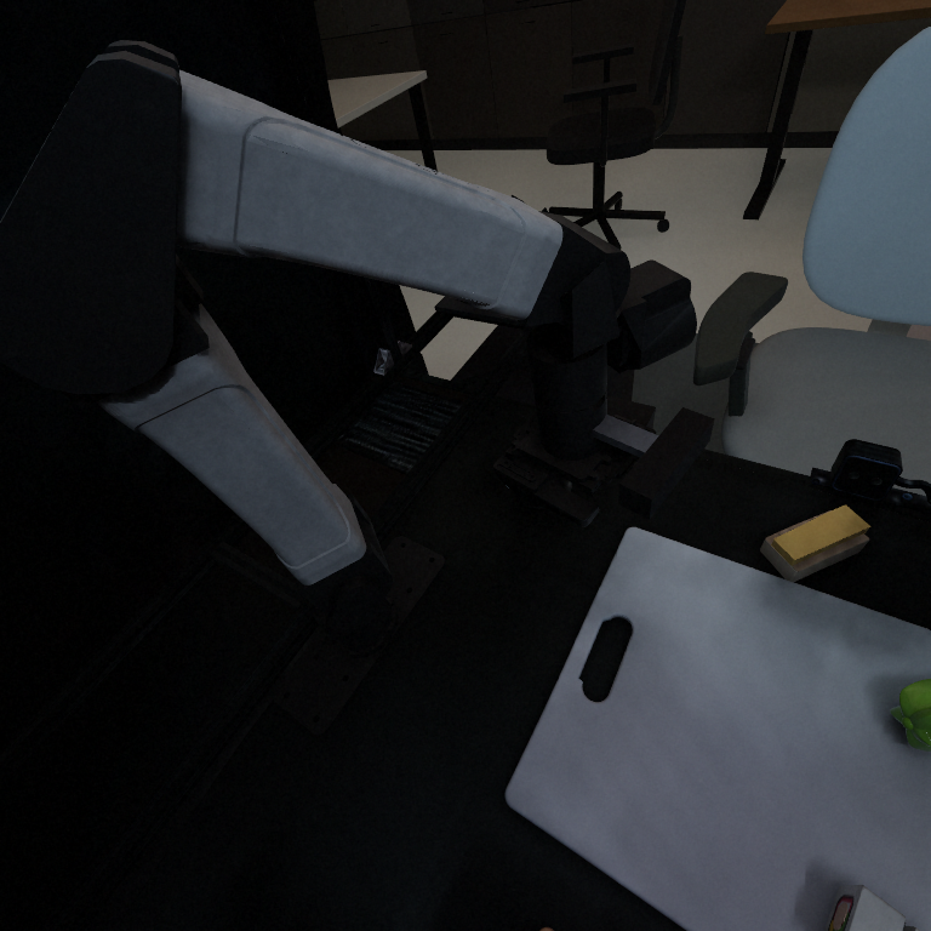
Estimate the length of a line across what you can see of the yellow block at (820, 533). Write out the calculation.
Real size ≈ 8.0 cm
Opposite edges: (779, 552), (860, 516)
Size in the image = √((860 - 779)² + (552 - 516)²) = 89 px
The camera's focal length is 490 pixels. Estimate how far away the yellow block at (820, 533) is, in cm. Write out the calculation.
Distance = focal length · real size / size in the image = 490 · 8.0 / 89 = 44.0 cm
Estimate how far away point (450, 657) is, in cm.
45.5
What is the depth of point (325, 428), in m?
0.681
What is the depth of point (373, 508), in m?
0.592
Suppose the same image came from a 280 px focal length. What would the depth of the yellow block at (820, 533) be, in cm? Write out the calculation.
Distance = focal length · real size / size in the image = 280 · 8.0 / 89 = 25.2 cm
